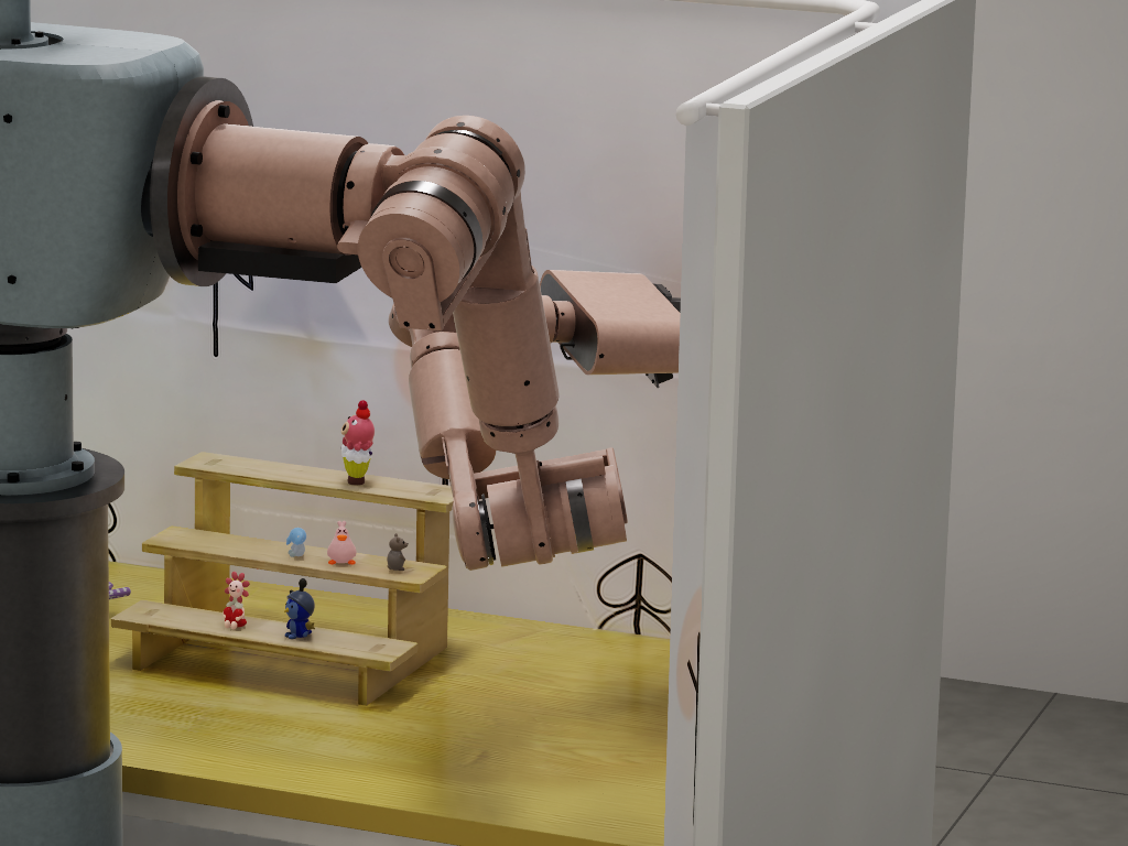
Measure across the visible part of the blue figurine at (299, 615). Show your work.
Physical size ≈ 5.6 cm
Edge pixels: (299, 579), (299, 637)
Size in pixels = 637 - 579 = 58 px
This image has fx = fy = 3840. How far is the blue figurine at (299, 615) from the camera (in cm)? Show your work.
Depth = focal length × physical size / size in pixels = 3840 × 5.6 / 58 = 370.8 cm
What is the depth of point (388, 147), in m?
2.99
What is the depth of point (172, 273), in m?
3.03
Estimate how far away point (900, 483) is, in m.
3.55
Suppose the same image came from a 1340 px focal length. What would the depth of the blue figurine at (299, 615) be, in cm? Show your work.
Depth = focal length × physical size / size in pixels = 1340 × 5.6 / 58 = 129.4 cm
